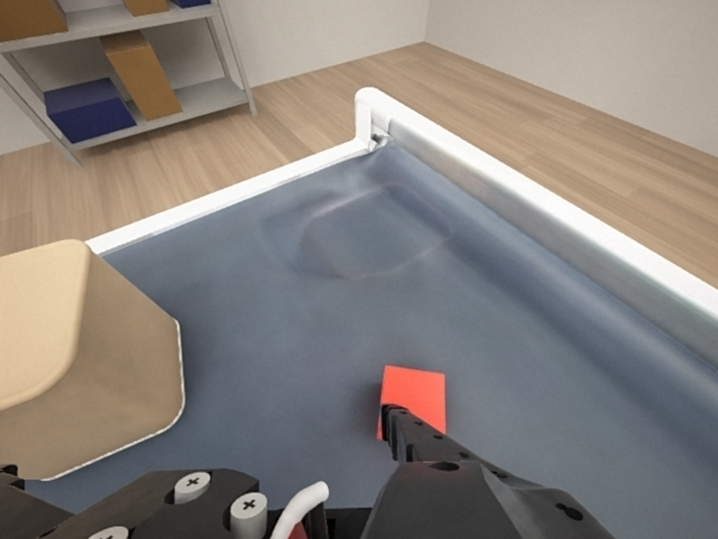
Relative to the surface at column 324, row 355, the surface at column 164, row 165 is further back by 1369 millimetres.
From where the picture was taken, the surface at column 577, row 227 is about 200 millimetres away.
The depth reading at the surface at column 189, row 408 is 163 millimetres.
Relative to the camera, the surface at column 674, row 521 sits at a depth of 132 millimetres.
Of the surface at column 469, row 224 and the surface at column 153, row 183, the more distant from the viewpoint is the surface at column 153, row 183.
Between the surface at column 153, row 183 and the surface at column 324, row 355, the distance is 1711 millimetres.
